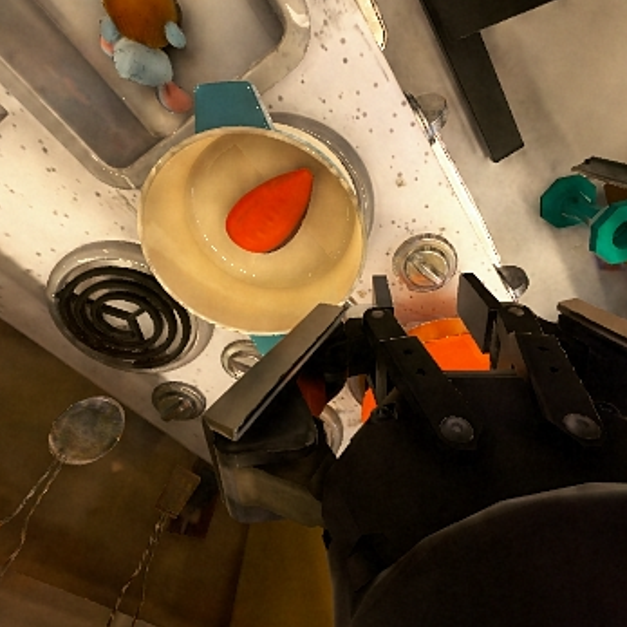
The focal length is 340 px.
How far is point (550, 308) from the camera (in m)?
1.008
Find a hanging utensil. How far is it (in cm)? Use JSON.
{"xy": [84, 430], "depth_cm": 25.7}
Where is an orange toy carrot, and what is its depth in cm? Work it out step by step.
Pixel: (286, 196)
Edge pixels: (235, 242), (312, 184)
Apparent size = √((312 - 235)² + (242 - 184)²) = 96 px
Actual size ≈ 6.3 cm
Distance from the camera = focal length × actual size / apparent size = 340 × 6.3 / 96 = 22.3 cm
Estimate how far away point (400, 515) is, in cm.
5.9
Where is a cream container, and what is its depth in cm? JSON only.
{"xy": [333, 232], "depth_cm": 24.6}
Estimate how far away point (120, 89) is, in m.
0.277
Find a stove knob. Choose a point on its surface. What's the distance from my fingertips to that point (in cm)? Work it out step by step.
Where the fingertips would meet: at (424, 290), depth ≈ 17.1 cm
Stove knob: at (423, 268), depth ≈ 26.4 cm
Ahead = object depth - fingertip depth = 26.4 - 17.1 = 9.3 cm
Right of the fingertips ≈ 2.2 cm
Down from the fingertips ≈ -1.0 cm
Straight-line distance = √(ahead² + right² + down²) = √(9.3² + 2.2² + (-1.0)²) = 9.6 cm
